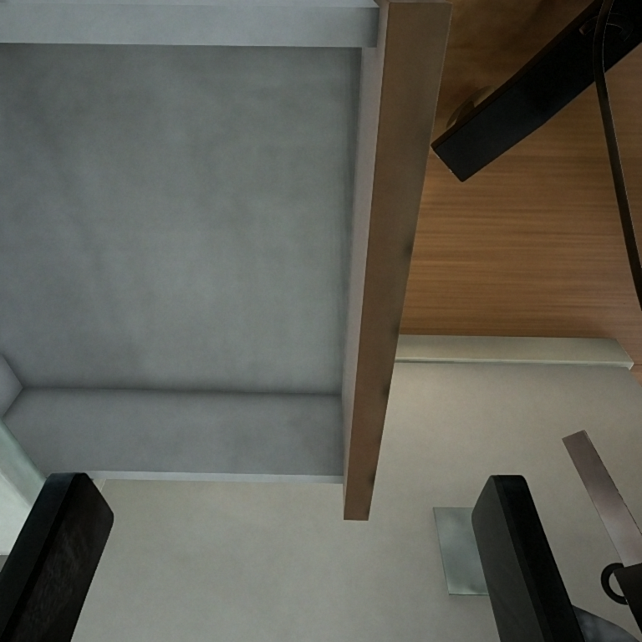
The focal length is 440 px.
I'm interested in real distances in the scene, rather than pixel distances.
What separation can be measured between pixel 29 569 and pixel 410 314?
0.918 metres

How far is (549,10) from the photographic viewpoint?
607 mm

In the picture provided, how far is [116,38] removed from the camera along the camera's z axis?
0.134 meters

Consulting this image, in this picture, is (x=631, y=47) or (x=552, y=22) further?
(x=552, y=22)

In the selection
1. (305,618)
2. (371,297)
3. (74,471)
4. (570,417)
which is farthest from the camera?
(570,417)

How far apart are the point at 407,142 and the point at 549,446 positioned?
81.2 centimetres

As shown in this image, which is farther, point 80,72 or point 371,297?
point 80,72

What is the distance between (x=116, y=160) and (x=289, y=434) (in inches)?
8.09

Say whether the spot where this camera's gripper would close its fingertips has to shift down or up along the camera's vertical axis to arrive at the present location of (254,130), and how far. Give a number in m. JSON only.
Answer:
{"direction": "up", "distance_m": 0.126}

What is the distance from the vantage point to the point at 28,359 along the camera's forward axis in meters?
0.326

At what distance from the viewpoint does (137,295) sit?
28.6 cm

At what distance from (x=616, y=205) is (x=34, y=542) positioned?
95.3 cm

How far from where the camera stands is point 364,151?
17.0cm

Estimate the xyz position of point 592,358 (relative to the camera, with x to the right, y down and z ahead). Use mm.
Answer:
(587, 80, 944)

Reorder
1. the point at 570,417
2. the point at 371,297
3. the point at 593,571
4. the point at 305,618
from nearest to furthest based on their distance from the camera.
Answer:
the point at 371,297 < the point at 305,618 < the point at 593,571 < the point at 570,417

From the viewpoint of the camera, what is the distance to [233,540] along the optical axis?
0.656 metres

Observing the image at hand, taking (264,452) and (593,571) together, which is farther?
(593,571)

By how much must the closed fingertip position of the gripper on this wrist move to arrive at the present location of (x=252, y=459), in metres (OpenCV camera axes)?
(-0.039, 0.064, 0.191)

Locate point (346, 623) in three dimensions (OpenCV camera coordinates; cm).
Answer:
(3.4, 39.9, 57.6)

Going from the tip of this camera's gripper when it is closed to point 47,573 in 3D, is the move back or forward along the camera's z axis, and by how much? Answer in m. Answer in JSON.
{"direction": "back", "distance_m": 0.029}

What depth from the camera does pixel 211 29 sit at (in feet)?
0.432

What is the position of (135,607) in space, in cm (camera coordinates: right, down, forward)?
(-24.9, 38.6, 58.8)

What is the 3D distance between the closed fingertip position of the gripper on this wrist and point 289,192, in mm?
165

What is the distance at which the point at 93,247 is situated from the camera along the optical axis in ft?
0.864

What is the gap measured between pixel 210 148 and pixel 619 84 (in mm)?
726

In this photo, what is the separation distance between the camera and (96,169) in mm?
232

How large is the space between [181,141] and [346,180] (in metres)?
0.087
